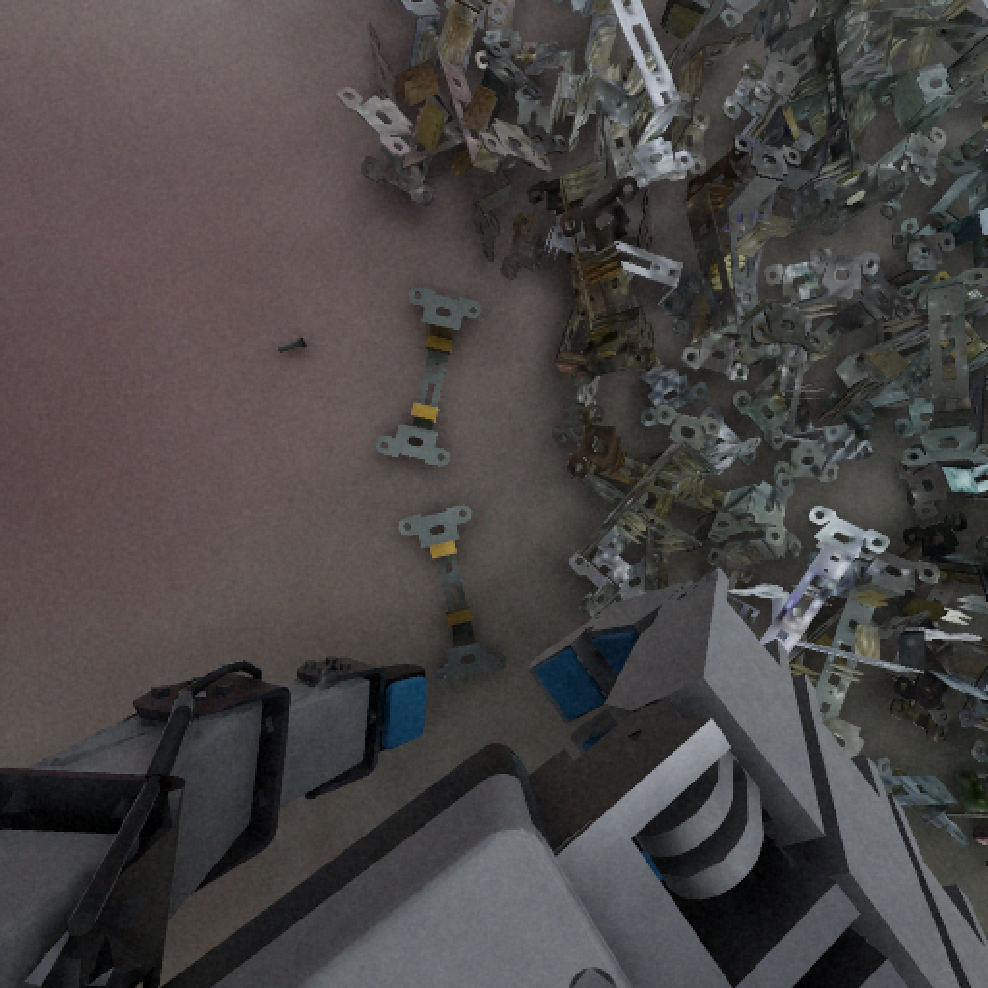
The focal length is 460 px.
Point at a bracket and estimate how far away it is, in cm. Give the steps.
Pixel: (483, 660)
Opposite edges: (434, 515), (470, 674)
Size in the image = sqrt((470 - 434)^2 + (674 - 515)^2) = 163 px
Actual size ≈ 7.5 cm
Distance = focal length * actual size / size in the image = 460 * 7.5 / 163 = 21.2 cm
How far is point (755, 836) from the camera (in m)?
0.06
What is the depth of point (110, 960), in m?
0.07
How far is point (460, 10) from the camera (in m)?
0.20
